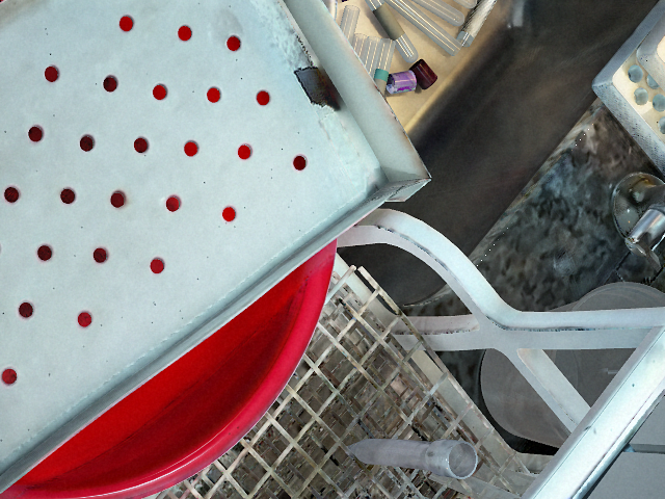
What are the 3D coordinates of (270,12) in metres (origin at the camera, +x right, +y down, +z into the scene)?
(-0.035, -0.134, 1.222)

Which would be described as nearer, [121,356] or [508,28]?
[121,356]

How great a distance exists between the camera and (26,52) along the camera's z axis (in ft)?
3.780

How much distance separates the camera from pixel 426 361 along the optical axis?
137.7 cm

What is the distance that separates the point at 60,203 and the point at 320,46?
0.179 meters

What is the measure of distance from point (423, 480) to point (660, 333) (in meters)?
0.284

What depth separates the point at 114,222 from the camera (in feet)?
3.850

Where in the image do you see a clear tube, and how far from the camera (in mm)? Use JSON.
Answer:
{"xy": [429, 27], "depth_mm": 1657}

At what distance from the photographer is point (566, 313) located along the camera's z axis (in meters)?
1.193

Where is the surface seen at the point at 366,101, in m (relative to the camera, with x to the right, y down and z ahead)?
(0.019, -0.084, 1.223)

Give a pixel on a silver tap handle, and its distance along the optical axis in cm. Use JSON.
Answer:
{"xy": [642, 240], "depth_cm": 143.6}

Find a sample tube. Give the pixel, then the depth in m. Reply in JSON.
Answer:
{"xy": [442, 7], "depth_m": 1.662}

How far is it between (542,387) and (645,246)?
7.98 inches

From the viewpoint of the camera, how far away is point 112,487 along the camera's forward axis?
3.826 ft

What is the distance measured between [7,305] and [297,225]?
7.04 inches

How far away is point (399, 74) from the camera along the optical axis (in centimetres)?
163.9

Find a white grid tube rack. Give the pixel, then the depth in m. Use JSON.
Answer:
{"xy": [307, 381], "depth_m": 1.303}

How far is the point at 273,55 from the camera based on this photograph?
1221 millimetres

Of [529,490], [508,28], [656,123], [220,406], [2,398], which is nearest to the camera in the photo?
[529,490]

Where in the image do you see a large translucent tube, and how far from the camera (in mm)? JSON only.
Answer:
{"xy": [390, 453], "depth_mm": 1247}

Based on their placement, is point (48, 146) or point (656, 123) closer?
point (48, 146)

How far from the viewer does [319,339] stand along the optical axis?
53.30 inches
